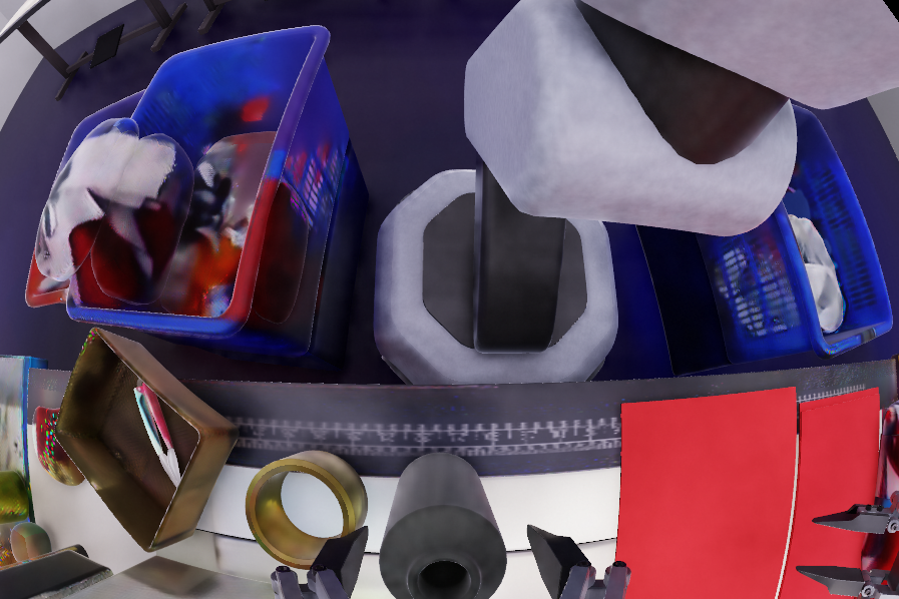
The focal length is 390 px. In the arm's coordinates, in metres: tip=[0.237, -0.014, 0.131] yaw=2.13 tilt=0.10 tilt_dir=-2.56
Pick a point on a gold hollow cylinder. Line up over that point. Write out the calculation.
Gold hollow cylinder: at (346, 484)
Spot straight below the gripper: (445, 493)
Error right in the picture ≈ -0.064 m
Error up in the picture ≈ 0.015 m
Picture right, in the arm's axes = (cos(yaw), sin(yaw)) = (cos(2.13), sin(2.13)) = (-0.531, 0.848)
Picture up, in the arm's axes = (-sin(yaw), cos(yaw)) = (-0.848, -0.531)
Move = error right × picture right + error up × picture up = -0.064 × (-0.531, 0.848) + 0.015 × (-0.848, -0.531) = (0.021, -0.062) m
New position = tip + move = (0.237, -0.014) + (0.021, -0.062) = (0.258, -0.076) m
Distance to move = √(0.021² + (-0.062)²) = 0.065 m
Already lined up (within 0.02 m)? 0.065 ≥ 0.02, so no
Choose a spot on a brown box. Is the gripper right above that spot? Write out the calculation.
Brown box: at (99, 415)
Spot straight below the gripper: (445, 493)
Error right in the picture ≈ -0.319 m
Error up in the picture ≈ 0.040 m
Picture right, in the arm's axes = (cos(yaw), sin(yaw)) = (cos(2.13), sin(2.13)) = (-0.531, 0.848)
Picture up, in the arm's axes = (-sin(yaw), cos(yaw)) = (-0.848, -0.531)
Move = error right × picture right + error up × picture up = -0.319 × (-0.531, 0.848) + 0.040 × (-0.848, -0.531) = (0.135, -0.292) m
New position = tip + move = (0.237, -0.014) + (0.135, -0.292) = (0.372, -0.306) m
Distance to move = √(0.135² + (-0.292)²) = 0.322 m
Lined up (within 0.02 m)? 0.322 ≥ 0.02, so no
